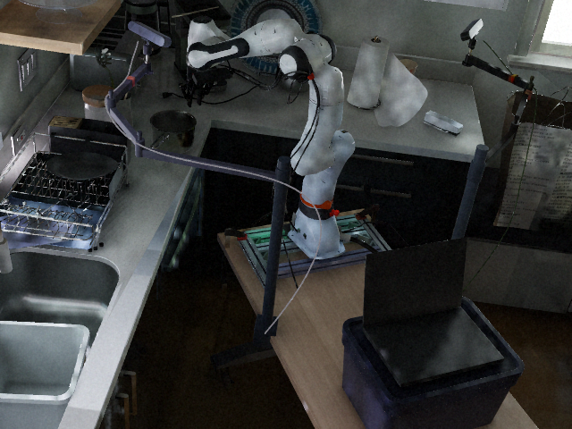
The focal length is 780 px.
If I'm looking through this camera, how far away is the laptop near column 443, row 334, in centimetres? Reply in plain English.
Looking through the camera, the laptop near column 443, row 334 is about 213 centimeters away.
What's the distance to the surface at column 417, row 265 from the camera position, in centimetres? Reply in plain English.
Measured from the camera, the surface at column 417, row 265 is 213 centimeters away.
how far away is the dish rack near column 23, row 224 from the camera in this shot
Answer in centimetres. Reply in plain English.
The camera sees the dish rack near column 23, row 224 at a depth of 238 centimeters.
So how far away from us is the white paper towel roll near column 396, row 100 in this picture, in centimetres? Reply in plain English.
The white paper towel roll near column 396, row 100 has a depth from the camera of 332 centimeters.
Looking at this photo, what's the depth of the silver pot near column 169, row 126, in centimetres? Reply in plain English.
Looking through the camera, the silver pot near column 169, row 126 is about 299 centimeters away.
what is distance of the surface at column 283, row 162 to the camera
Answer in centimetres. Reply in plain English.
The surface at column 283, row 162 sits 207 centimeters from the camera.
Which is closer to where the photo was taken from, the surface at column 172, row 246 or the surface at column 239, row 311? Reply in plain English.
Between the surface at column 172, row 246 and the surface at column 239, row 311, the lens is nearest to the surface at column 172, row 246.
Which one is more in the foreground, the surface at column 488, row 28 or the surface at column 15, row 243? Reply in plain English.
Of the surface at column 15, row 243 and the surface at column 488, row 28, the one nearer the lens is the surface at column 15, row 243.
